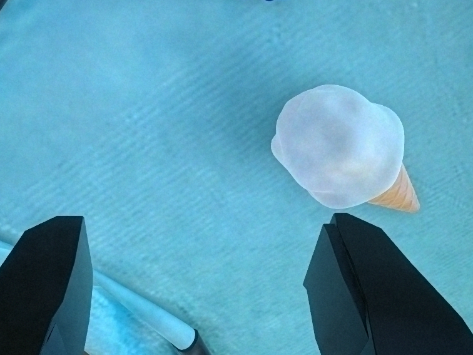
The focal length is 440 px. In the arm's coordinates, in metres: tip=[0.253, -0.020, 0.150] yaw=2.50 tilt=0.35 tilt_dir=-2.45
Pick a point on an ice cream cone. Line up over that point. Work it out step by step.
Ice cream cone: pixel (366, 153)
Where the gripper would land: (172, 132)
Error right in the picture ≈ 0.061 m
Error up in the picture ≈ 0.005 m (measured parallel to the ground, though from here the point appears below the landing spot)
Picture right, in the arm's axes = (cos(yaw), sin(yaw)) = (cos(2.50), sin(2.50)) = (-0.801, 0.598)
Picture up, in the arm's axes = (-sin(yaw), cos(yaw)) = (-0.598, -0.801)
Move = error right · picture right + error up · picture up = 0.061 · (-0.801, 0.598) + 0.005 · (-0.598, -0.801) = (-0.052, 0.032) m
Goal = tip + move = (0.253, -0.020) + (-0.052, 0.032) = (0.201, 0.012) m
Length of the move = √((-0.052)² + 0.032²) = 0.061 m
Lined up already (within 0.02 m)? 0.061 ≥ 0.02, so no
